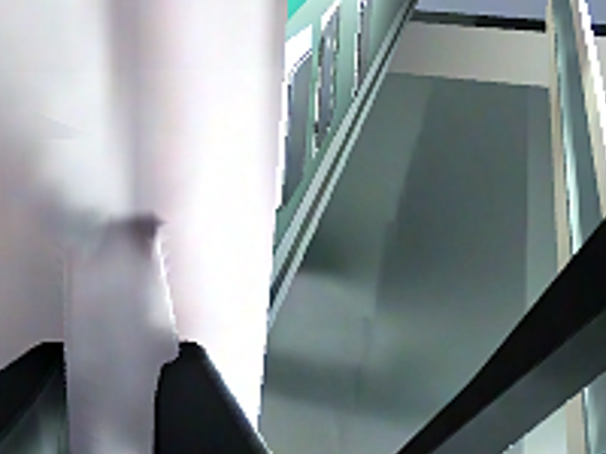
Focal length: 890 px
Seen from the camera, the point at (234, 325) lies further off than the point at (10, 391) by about 21 mm.
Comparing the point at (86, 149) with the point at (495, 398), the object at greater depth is the point at (495, 398).
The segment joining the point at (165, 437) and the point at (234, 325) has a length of 29 mm.
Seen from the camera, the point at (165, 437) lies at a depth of 53 mm.
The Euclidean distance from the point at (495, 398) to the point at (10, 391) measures 91 mm.
